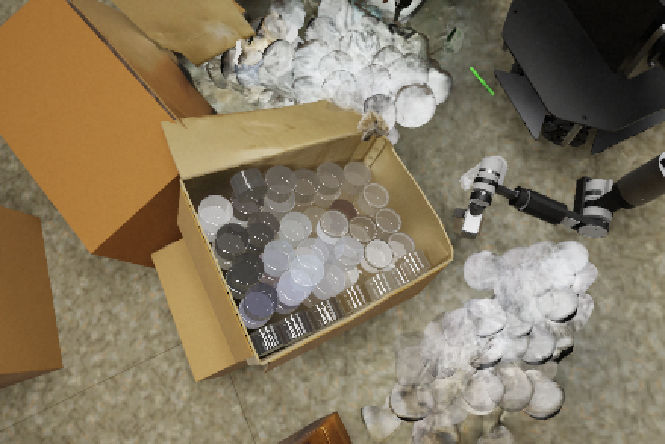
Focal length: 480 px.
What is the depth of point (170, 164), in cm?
134.8
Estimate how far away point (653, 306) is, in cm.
148.1
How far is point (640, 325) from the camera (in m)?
1.477
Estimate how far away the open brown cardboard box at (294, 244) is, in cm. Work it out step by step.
Physical size ≈ 69.8 cm
Opposite edges: (203, 283), (422, 191)
Apparent size = √((422 − 203)² + (283 − 191)²) = 238 px
Depth = focal length × physical size ÷ apparent size = 480 × 69.8 ÷ 238 = 140.8 cm
